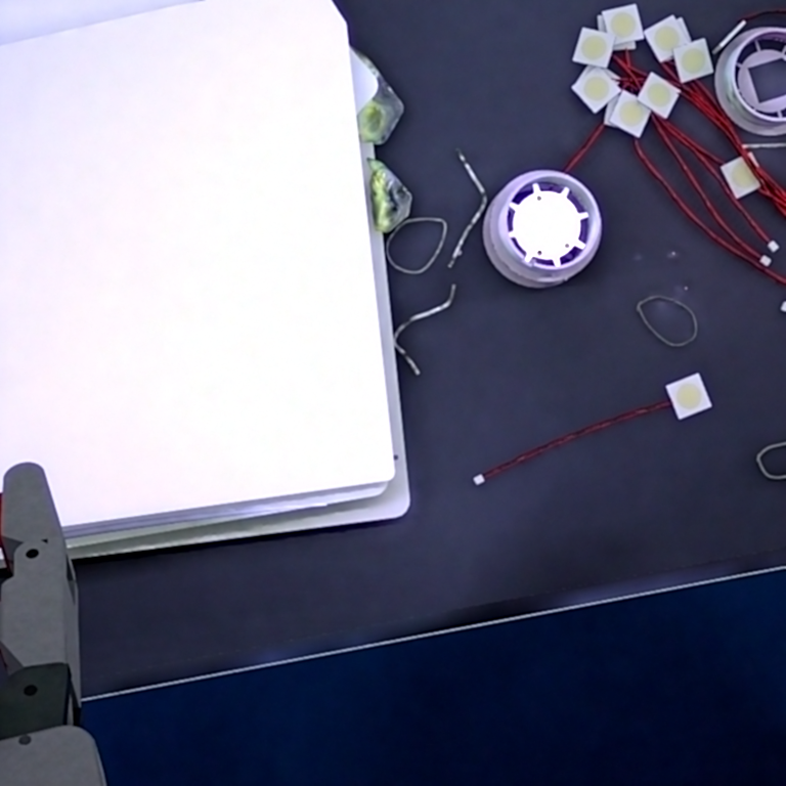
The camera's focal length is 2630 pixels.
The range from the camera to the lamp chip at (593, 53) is 138 centimeters.
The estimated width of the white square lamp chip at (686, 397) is 2 centimeters.
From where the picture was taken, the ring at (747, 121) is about 139 centimeters away.
